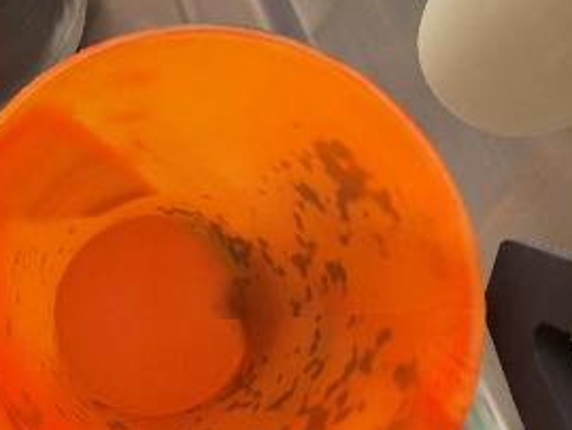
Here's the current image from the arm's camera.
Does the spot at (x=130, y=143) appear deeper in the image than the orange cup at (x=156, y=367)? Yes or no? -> no
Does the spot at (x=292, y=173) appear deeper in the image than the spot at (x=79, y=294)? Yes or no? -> no
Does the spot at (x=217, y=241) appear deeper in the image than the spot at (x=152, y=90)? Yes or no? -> yes
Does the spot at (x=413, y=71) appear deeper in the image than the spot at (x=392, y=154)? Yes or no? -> yes
